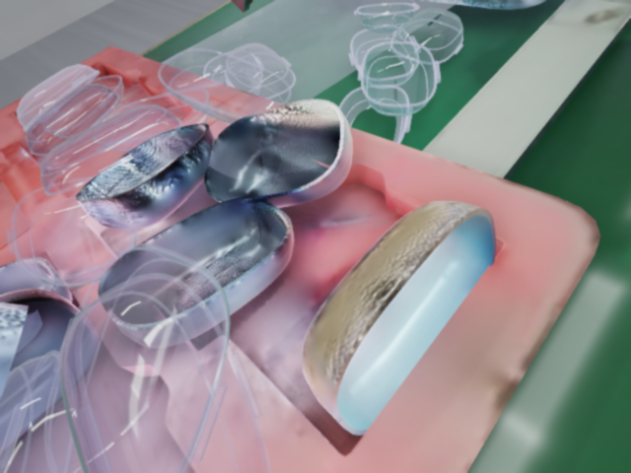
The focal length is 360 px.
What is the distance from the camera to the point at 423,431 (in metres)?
0.084

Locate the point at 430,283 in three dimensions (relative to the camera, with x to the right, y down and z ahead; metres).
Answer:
(0.036, 0.015, 0.114)

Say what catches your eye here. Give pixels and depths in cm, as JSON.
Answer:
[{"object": "dark grey case", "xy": [270, 159], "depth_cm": 16.4}, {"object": "clear shell", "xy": [200, 406], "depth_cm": 7.1}]

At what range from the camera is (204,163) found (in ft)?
0.496

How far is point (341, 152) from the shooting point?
0.412ft

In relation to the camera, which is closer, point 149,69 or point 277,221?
point 277,221

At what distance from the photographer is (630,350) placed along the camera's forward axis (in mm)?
115

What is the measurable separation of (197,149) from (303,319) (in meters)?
0.081

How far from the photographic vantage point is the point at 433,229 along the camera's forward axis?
8.3cm

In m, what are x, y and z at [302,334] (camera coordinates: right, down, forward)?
(-0.004, 0.032, 0.118)

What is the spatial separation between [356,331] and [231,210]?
84mm

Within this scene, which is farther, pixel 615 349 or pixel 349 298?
pixel 615 349

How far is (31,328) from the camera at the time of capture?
0.412 feet

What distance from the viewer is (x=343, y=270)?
5.09 inches

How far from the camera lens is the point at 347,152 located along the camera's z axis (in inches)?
5.10

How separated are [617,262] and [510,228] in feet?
0.182

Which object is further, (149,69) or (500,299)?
(149,69)

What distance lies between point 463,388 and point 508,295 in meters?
0.029
